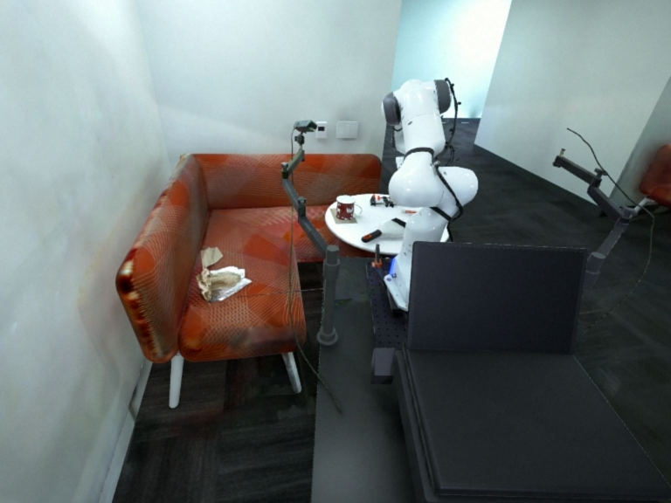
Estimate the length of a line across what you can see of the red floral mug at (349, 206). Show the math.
Physical size ≈ 12.3 cm
Opposite edges: (349, 195), (349, 220)
Size in pixels = 220 − 195 = 25 px
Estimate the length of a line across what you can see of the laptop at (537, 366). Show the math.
Physical size ≈ 44.8 cm
Opposite edges: (534, 496), (541, 246)
Size in pixels = √((541 − 534)² + (496 − 246)²) = 250 px
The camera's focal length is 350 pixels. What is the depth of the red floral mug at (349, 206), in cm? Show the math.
Depth = focal length × physical size / size in pixels = 350 × 12.3 / 25 = 172.2 cm
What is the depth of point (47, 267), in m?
0.991
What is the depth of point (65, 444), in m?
1.021
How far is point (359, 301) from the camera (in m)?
1.119
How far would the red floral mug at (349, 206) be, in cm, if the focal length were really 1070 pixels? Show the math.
Depth = focal length × physical size / size in pixels = 1070 × 12.3 / 25 = 526.4 cm
